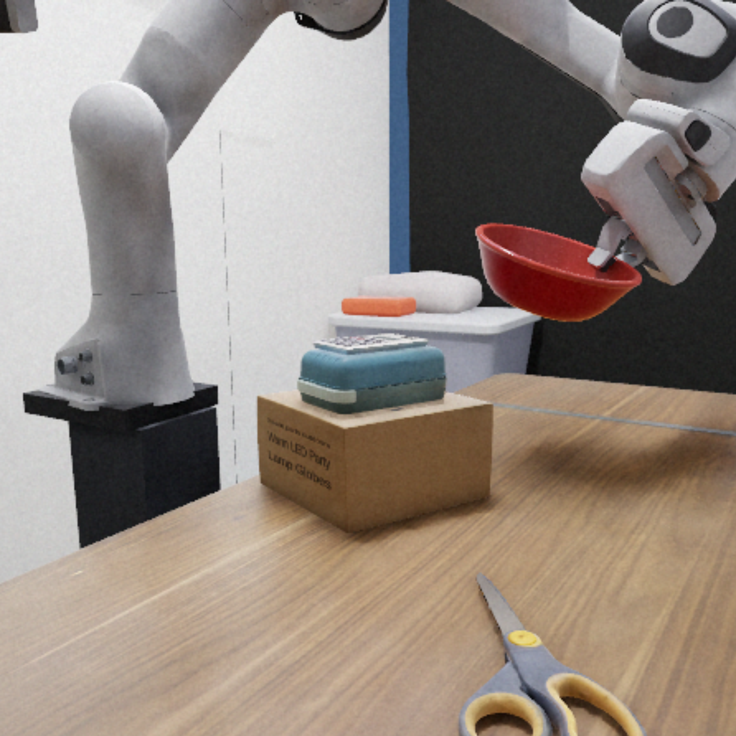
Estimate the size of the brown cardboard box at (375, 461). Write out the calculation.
Actual size ≈ 20.9 cm
Opposite edges: (259, 460), (491, 463)
Size in pixels = √((491 - 259)² + (463 - 460)²) = 232 px
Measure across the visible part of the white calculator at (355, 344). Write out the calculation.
Actual size ≈ 9.2 cm
Opposite edges: (318, 348), (423, 339)
Size in pixels = √((423 - 318)² + (348 - 339)²) = 105 px
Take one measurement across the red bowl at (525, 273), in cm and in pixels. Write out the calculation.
Actual size ≈ 13.3 cm
Opposite edges: (480, 253), (618, 299)
Size in pixels = √((618 - 480)² + (299 - 253)²) = 145 px
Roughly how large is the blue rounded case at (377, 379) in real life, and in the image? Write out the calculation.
Actual size ≈ 13.1 cm
Opposite edges: (297, 383), (446, 377)
Size in pixels = √((446 - 297)² + (383 - 377)²) = 149 px
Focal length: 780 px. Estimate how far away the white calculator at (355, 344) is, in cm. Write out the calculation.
Distance = focal length × actual size / size in pixels = 780 × 9.2 / 105 = 68.3 cm
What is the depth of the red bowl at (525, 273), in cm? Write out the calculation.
Distance = focal length × actual size / size in pixels = 780 × 13.3 / 145 = 71.5 cm
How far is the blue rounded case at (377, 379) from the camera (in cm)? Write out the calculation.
Distance = focal length × actual size / size in pixels = 780 × 13.1 / 149 = 68.6 cm
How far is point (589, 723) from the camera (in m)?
0.382
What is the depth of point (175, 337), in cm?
101.8
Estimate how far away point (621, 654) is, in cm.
44.1
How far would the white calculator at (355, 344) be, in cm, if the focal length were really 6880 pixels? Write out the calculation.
Distance = focal length × actual size / size in pixels = 6880 × 9.2 / 105 = 602.8 cm
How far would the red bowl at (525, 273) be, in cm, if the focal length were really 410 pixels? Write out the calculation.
Distance = focal length × actual size / size in pixels = 410 × 13.3 / 145 = 37.6 cm
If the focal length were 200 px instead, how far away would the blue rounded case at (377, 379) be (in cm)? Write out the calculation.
Distance = focal length × actual size / size in pixels = 200 × 13.1 / 149 = 17.6 cm
